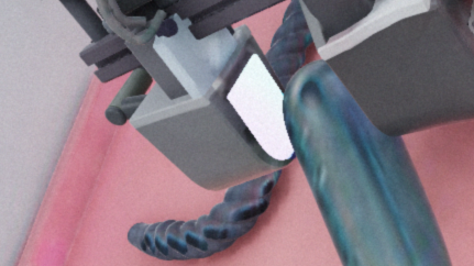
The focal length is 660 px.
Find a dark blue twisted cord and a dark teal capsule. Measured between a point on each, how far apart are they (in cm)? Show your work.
Dark blue twisted cord: at (175, 240), depth ≈ 25.9 cm
Dark teal capsule: at (382, 254), depth ≈ 14.4 cm
Gap in the image plane ≈ 7.0 cm
Depth gap = 25.9 − 14.4 = 11.5 cm
Distance = √(gap in the image plane² + depth gap²) = √(7.0² + 11.5²) = 13.5 cm
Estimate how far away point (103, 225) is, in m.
0.32
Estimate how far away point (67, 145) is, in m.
0.35
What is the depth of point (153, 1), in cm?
14.6
